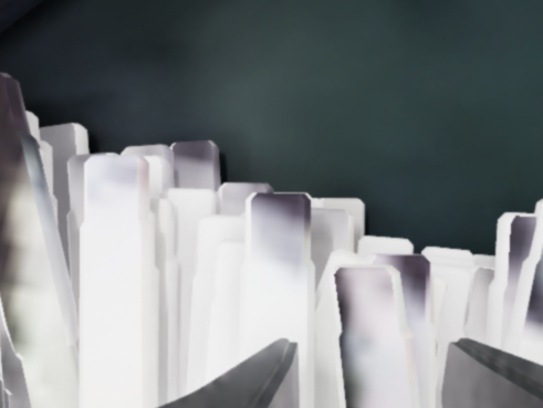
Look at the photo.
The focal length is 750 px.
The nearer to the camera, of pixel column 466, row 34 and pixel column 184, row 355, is pixel column 184, row 355.
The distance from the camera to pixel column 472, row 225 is 15.4cm.
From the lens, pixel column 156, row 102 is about 16.0cm away.
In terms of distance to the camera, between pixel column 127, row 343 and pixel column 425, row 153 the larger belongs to pixel column 425, row 153.
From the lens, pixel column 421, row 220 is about 15.4cm away.
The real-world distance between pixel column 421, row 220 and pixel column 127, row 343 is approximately 6.7cm.
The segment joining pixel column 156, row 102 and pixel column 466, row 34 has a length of 6.8cm.
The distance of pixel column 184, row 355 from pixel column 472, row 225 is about 6.5cm.
